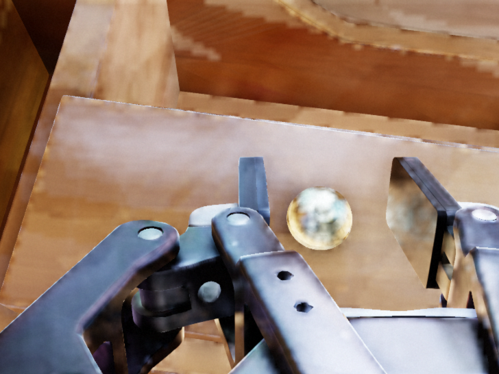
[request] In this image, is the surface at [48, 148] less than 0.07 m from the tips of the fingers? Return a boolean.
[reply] false
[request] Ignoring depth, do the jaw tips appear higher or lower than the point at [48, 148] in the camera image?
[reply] lower
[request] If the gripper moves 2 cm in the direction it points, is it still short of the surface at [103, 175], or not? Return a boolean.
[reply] true
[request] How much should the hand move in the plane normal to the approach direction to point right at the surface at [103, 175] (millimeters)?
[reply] left 74 mm, then down 11 mm
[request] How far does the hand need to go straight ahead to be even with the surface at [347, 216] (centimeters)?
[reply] 0.8 cm
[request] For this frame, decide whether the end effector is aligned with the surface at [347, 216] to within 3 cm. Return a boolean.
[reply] true
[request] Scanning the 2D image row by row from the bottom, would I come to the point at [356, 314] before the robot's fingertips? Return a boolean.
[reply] true
